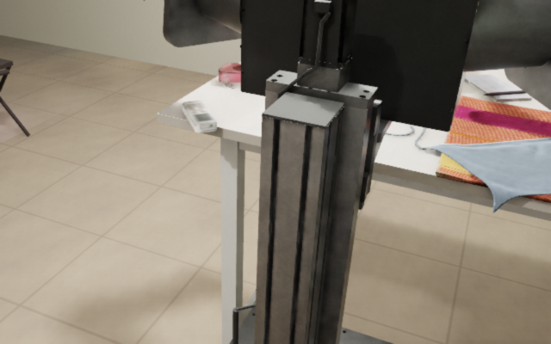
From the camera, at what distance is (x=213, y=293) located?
2.167 metres

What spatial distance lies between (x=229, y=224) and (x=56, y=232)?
1.385m

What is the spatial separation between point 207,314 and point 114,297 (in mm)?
381

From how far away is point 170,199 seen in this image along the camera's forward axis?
2752 mm

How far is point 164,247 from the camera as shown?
241.4 centimetres

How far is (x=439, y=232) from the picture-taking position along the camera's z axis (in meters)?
2.605

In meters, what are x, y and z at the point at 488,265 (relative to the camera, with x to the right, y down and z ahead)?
(0.947, 0.415, 2.402)

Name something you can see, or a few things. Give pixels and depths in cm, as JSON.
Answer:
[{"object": "blue-grey cloth", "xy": [526, 164], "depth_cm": 106.8}]

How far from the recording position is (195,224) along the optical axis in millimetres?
2573

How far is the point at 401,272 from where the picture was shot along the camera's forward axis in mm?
2335

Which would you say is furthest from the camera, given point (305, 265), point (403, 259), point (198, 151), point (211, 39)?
point (198, 151)

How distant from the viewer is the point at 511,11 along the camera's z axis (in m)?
0.705

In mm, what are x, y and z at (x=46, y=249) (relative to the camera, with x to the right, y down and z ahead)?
(-999, 340, 2362)

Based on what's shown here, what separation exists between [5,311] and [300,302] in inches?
66.43

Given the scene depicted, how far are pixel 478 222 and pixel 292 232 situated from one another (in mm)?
2229

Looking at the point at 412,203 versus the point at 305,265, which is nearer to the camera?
the point at 305,265

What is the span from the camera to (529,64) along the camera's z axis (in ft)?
2.458

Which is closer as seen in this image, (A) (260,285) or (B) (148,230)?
(A) (260,285)
